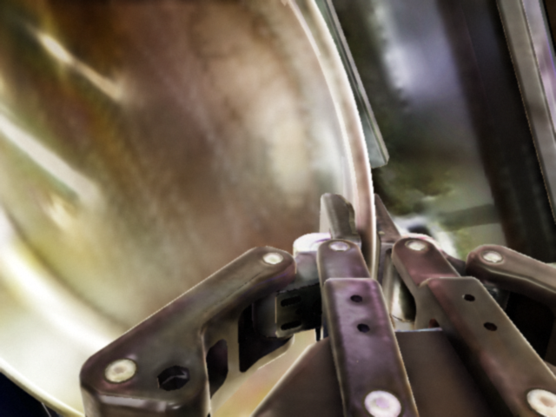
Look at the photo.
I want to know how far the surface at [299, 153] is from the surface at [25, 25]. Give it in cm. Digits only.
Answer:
14.9
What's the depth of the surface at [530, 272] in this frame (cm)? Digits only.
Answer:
11.3
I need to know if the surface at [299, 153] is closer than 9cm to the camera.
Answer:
no
